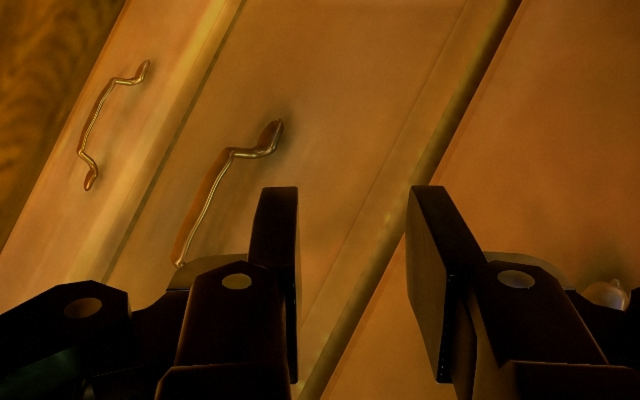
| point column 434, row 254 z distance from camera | 0.09 meters |
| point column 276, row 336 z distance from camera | 0.06 meters |
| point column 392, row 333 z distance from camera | 0.20 meters |
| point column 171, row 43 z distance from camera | 0.48 meters |
